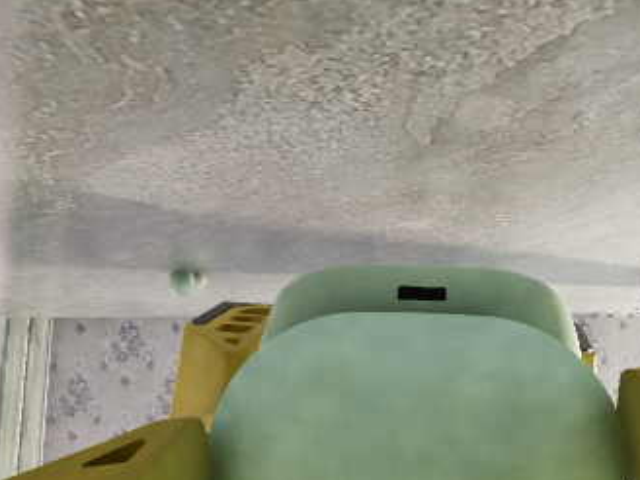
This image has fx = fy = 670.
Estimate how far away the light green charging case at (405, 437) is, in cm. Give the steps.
Real size ≈ 5.8 cm
Opposite edges: (209, 437), (623, 437)
Size in pixels = 623 − 209 = 414 px
Distance = focal length × real size / size in pixels = 670 × 5.8 / 414 = 9.4 cm
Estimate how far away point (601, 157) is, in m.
0.207
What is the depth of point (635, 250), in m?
0.379
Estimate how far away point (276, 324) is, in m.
0.117
